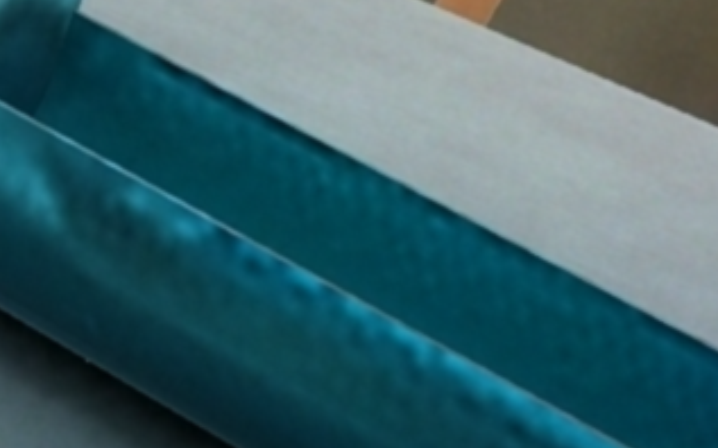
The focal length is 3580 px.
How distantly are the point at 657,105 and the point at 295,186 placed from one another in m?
0.274

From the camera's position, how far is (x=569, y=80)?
824 mm

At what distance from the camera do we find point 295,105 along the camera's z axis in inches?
28.69

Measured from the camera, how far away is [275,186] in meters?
0.569

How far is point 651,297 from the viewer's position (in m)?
0.679

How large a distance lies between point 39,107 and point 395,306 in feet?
0.253

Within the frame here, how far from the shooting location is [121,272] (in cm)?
51.7

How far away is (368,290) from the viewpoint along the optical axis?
55.8cm

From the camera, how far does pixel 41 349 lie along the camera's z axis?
1.804ft

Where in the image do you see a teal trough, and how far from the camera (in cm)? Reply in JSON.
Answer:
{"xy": [186, 234], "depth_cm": 50.9}

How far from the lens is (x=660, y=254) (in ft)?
2.328

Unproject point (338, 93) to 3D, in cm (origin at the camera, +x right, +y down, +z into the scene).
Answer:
(-0.4, -2.7, 74.8)

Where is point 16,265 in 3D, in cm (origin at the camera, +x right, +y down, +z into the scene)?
(-5.1, 0.6, 53.2)
